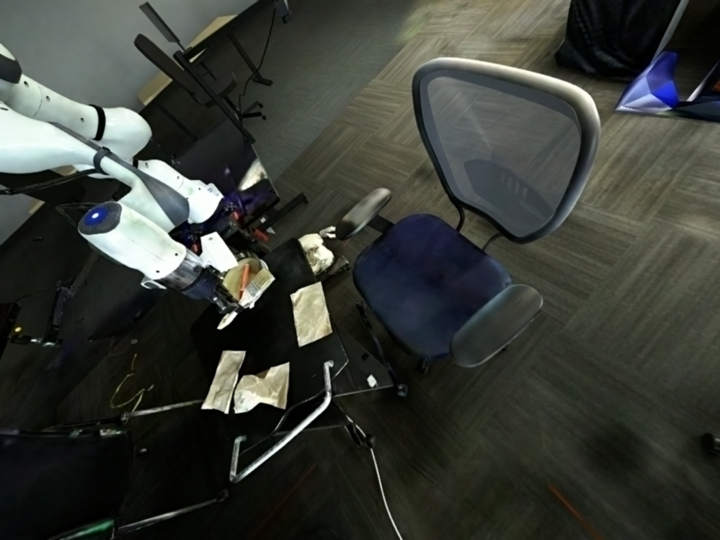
Query: What distance is the beige cloth located at (267, 381) from the camera at? Reply in plain English.
Result: Somewhere near 66.6cm.
Query: Please report the distance between the lens and the office chair located at (501, 148). Reply in plain English.
Result: Roughly 62.6cm from the viewpoint.
Query: does the paint brush located at (256, 288) sit closer to the lens than the point at (117, 421) does
Result: yep
